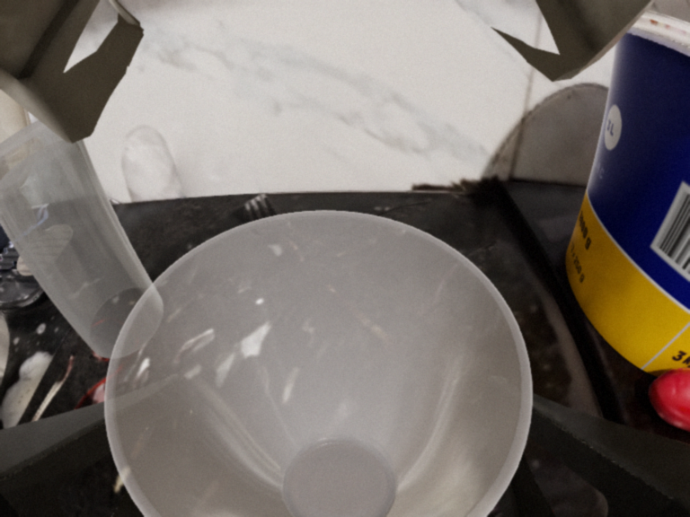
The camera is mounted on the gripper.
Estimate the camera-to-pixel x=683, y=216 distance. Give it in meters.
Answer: Around 0.099 m.
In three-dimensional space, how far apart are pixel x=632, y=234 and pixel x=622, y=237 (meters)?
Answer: They're about 0.009 m apart.
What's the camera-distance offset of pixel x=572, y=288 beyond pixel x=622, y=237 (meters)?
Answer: Roughly 0.056 m.
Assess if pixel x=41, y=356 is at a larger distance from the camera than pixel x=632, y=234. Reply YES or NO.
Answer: YES
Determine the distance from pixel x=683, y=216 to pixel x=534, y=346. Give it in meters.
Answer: Somewhere around 0.119 m.
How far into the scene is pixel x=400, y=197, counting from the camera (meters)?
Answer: 0.303 m or so.
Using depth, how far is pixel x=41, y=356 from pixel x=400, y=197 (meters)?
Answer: That's roughly 0.331 m.
